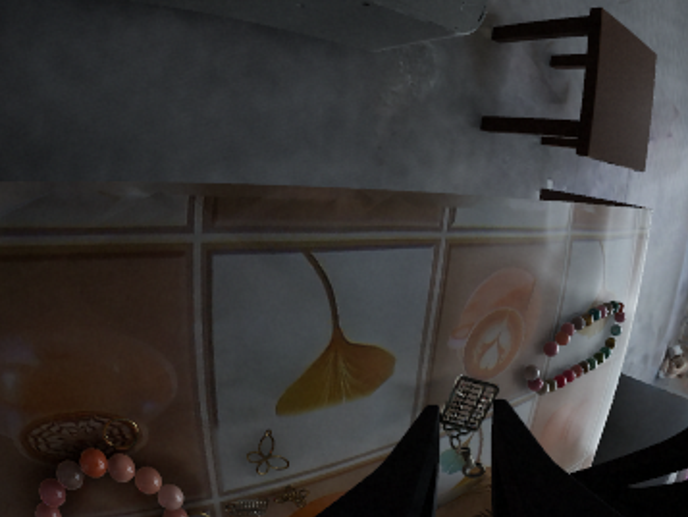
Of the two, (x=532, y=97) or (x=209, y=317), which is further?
(x=532, y=97)

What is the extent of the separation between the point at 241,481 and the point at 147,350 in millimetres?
68

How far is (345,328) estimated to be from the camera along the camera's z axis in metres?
0.169

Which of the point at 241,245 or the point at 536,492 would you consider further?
the point at 241,245

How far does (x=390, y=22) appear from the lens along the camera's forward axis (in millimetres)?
455

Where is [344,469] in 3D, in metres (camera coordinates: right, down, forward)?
(-0.003, 0.095, 0.187)

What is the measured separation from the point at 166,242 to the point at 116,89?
1.628ft

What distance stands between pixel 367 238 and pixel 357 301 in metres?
0.025

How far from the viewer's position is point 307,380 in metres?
0.165

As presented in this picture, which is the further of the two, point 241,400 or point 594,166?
point 594,166

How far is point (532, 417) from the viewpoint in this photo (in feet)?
0.857

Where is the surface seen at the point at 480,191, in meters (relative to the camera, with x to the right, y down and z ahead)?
(0.277, -0.136, 0.868)

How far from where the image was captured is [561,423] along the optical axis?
11.18 inches

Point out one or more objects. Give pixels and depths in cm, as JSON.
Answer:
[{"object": "multicolour bead bracelet", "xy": [529, 371], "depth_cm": 23.4}, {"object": "pink bead bracelet", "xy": [174, 498], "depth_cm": 13.6}, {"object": "wooden stool", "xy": [608, 116], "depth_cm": 62.1}]

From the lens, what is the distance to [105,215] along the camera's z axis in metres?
0.116

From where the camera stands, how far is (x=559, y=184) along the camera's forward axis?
1006mm

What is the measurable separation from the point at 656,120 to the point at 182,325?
1669 millimetres

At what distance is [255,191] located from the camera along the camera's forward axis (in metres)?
0.138
